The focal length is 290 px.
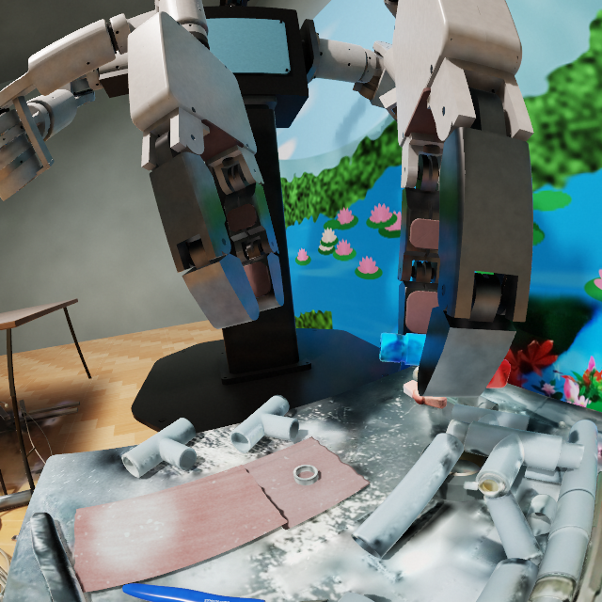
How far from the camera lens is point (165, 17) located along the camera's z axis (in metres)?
0.149

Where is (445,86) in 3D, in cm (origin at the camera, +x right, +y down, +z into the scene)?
(6.3, -9.4, 9.4)

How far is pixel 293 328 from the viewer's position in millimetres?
563

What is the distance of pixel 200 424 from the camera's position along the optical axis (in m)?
0.381

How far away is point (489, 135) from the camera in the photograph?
86mm

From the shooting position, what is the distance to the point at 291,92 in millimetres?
490

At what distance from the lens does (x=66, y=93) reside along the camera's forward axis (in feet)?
1.157

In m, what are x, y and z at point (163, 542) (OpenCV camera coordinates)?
(-0.098, 0.171, 0.143)

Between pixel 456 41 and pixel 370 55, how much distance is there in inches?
27.99

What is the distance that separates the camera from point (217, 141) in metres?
0.231

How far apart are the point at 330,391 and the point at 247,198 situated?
32.6cm

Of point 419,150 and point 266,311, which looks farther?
point 266,311

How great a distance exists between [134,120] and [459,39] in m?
0.210

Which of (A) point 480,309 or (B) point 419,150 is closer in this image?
(A) point 480,309

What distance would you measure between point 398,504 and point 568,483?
0.419ft

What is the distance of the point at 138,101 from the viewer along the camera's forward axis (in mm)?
159

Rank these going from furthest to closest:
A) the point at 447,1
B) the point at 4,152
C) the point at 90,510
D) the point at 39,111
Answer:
the point at 39,111, the point at 4,152, the point at 90,510, the point at 447,1
